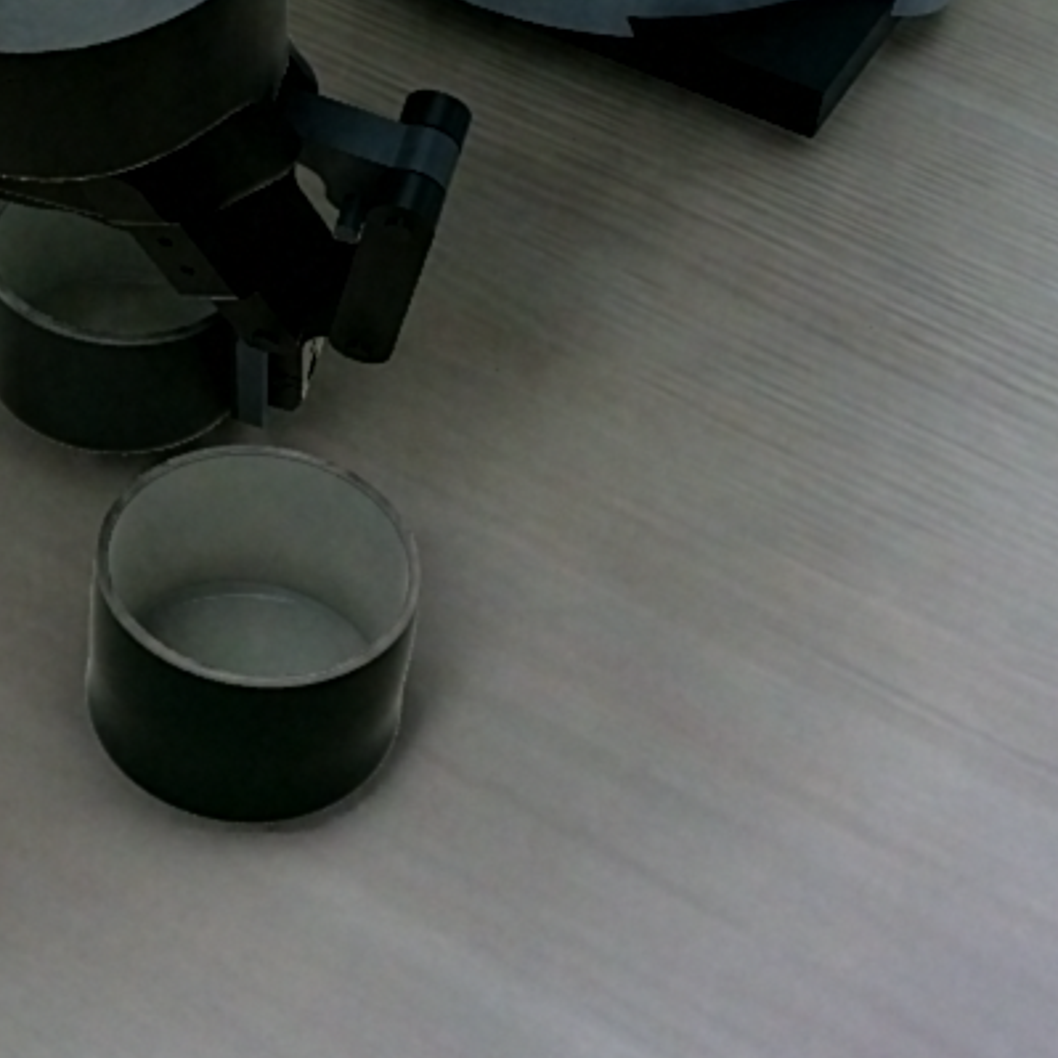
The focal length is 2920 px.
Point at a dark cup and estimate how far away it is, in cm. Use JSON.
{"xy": [184, 677], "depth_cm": 48.9}
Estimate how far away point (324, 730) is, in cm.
49.7
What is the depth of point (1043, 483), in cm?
59.4
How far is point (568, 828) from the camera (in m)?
0.519
